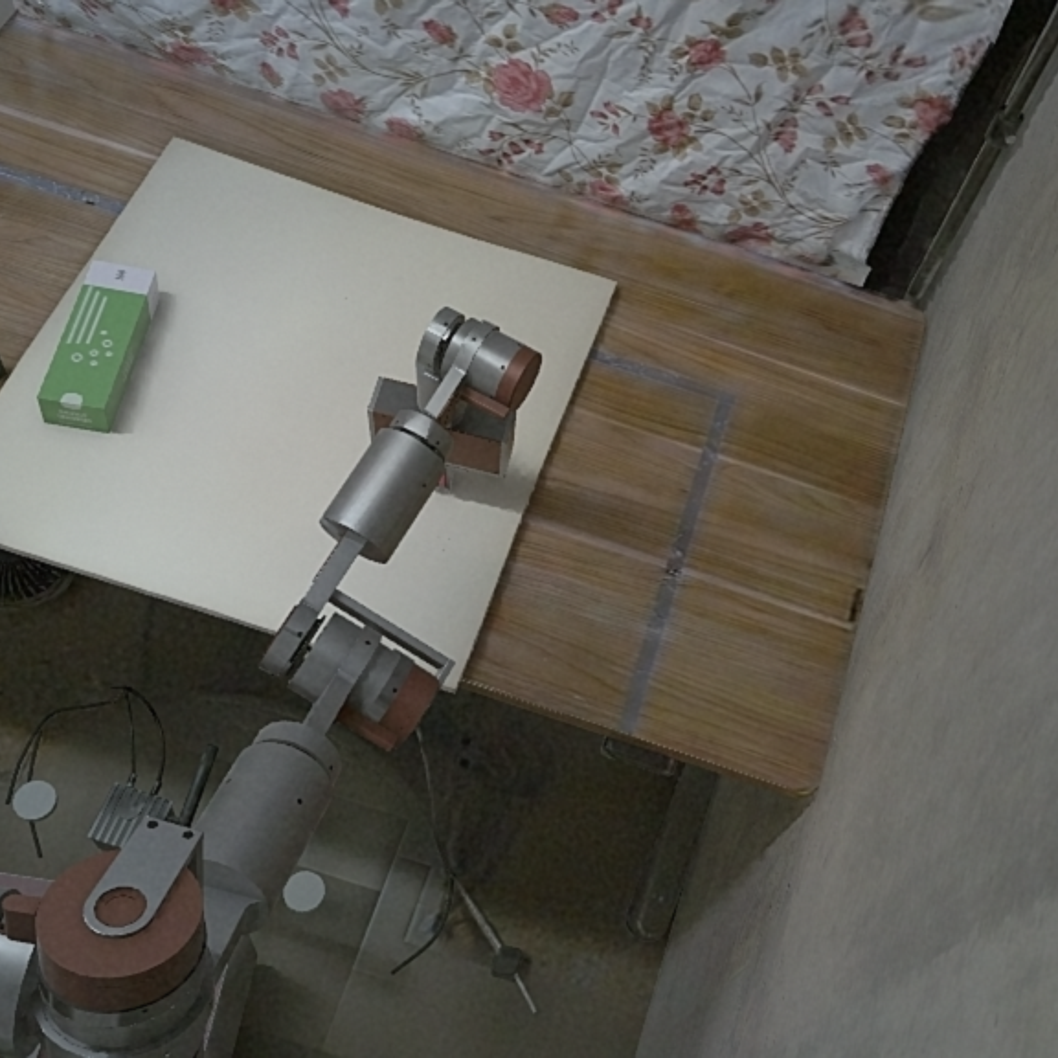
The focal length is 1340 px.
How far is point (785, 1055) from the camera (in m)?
1.209
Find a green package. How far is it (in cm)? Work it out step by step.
Pixel: (123, 324)
Edges: (69, 426), (128, 266)
Span in the image = sqrt((128 - 69)^2 + (426 - 266)^2) = 171 px
Real span ≈ 21.0 cm
Distance = focal length * real span / span in the image = 1340 * 21.0 / 171 = 164.6 cm
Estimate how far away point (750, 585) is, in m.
1.588
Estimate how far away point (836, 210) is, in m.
1.778
